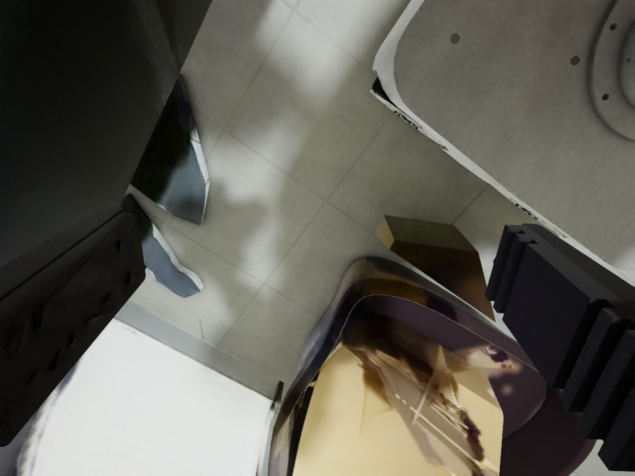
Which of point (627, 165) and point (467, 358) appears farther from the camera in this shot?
point (467, 358)

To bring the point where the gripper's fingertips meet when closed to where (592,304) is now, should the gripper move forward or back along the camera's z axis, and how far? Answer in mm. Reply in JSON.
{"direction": "back", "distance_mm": 25}

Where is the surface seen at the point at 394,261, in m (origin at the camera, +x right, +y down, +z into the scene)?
(0.210, 0.065, 0.982)

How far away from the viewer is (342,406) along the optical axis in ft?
2.677

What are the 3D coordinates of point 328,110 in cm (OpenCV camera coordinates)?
(2.5, -29.5, 83.6)

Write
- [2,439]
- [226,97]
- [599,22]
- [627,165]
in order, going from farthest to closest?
[226,97]
[627,165]
[599,22]
[2,439]

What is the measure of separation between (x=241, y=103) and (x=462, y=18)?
20.16 inches

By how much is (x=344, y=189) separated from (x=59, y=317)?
87.5cm

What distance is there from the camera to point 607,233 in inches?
23.33

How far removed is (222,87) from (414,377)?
0.776m

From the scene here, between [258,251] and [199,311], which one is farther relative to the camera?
[199,311]

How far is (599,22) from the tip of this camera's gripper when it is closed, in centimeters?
62.2

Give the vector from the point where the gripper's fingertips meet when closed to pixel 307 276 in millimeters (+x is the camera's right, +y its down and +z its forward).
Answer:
(-29, 103, 935)

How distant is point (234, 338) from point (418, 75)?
88.6cm

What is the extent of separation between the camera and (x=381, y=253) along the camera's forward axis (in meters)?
0.974

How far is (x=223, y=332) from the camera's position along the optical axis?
1.091 m

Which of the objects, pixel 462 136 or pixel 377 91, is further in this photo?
pixel 377 91

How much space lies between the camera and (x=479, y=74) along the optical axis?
506 mm

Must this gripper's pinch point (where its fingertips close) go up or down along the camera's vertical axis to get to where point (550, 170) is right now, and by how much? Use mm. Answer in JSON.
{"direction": "up", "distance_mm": 107}

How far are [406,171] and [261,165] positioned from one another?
357 millimetres

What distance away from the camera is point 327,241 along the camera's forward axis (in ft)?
3.164

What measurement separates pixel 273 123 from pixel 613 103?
62.8cm

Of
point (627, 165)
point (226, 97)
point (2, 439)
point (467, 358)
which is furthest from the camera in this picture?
point (467, 358)

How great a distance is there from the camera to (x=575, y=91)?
51.1 centimetres

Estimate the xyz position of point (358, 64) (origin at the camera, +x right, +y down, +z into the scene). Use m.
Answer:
(0.090, -0.383, 0.796)

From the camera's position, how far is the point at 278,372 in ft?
3.756

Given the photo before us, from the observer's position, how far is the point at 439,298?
720 millimetres
